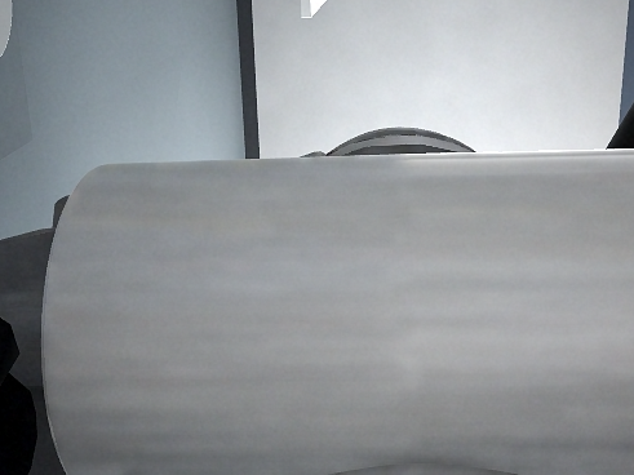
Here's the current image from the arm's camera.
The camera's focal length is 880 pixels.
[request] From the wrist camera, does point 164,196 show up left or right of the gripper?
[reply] left
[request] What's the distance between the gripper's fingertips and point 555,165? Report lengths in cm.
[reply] 2.2 cm
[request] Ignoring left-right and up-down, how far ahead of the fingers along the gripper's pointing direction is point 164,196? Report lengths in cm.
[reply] 0.7 cm
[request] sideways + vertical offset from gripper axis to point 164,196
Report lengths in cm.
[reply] left by 2.6 cm / up by 1.4 cm
